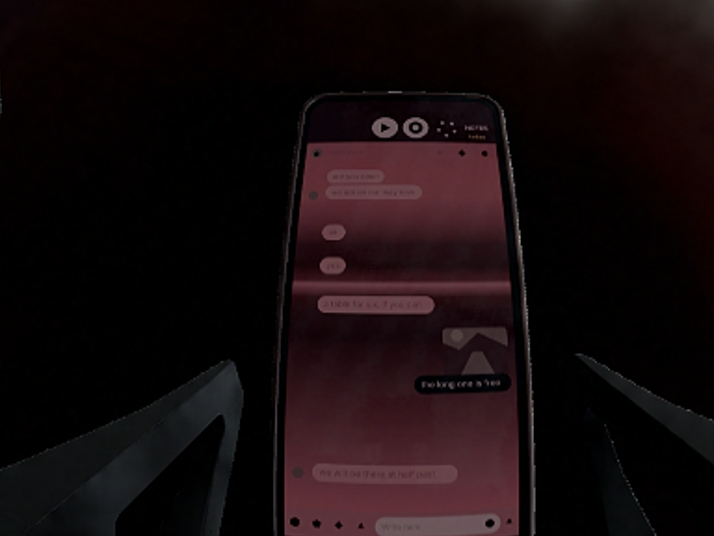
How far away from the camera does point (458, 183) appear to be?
141 millimetres

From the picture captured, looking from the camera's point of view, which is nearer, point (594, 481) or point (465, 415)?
point (594, 481)

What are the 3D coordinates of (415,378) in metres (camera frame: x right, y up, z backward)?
(0.016, -0.032, -0.123)

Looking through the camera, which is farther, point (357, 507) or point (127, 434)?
point (357, 507)

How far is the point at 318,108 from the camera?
157 mm

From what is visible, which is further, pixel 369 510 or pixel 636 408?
pixel 369 510

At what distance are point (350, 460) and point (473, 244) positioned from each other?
75 millimetres

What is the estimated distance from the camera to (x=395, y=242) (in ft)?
0.448

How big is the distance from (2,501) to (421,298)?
0.115 meters

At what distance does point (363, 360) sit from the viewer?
0.413 ft

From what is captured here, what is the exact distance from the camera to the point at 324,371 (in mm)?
126

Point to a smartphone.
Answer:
(382,494)

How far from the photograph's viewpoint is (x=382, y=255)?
136 millimetres

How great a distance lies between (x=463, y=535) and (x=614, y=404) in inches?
2.37

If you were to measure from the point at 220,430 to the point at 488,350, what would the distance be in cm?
7.7

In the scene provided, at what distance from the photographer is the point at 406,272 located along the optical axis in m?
0.133

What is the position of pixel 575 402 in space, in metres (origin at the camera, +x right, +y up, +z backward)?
(0.054, -0.035, -0.098)

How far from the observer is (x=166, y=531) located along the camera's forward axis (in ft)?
0.285
